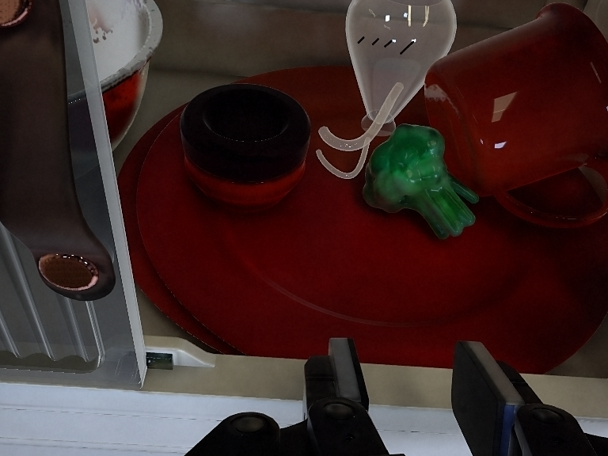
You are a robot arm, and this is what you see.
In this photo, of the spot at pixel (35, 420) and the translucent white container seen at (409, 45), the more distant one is the translucent white container seen at (409, 45).
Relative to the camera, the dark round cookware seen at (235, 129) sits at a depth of 299 mm.
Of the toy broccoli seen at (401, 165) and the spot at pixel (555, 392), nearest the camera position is the spot at pixel (555, 392).
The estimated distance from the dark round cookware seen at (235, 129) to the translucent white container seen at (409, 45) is 99 mm.
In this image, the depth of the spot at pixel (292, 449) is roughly 115 mm.
